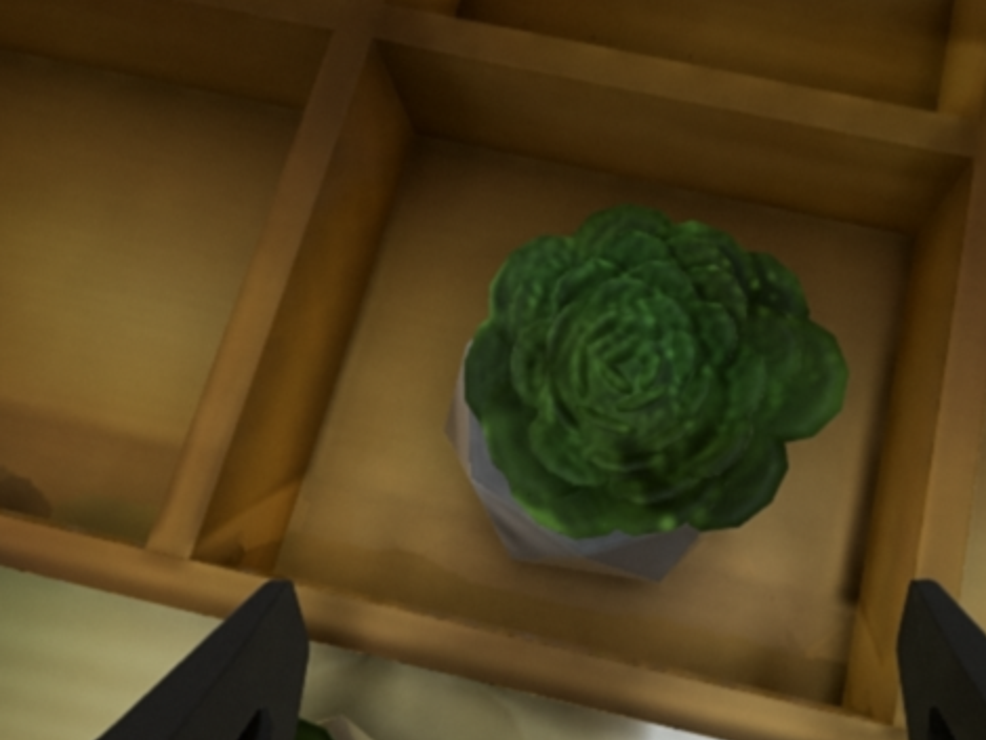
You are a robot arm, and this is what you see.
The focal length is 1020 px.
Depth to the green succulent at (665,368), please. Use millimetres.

181 millimetres

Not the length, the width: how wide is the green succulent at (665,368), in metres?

0.073 metres

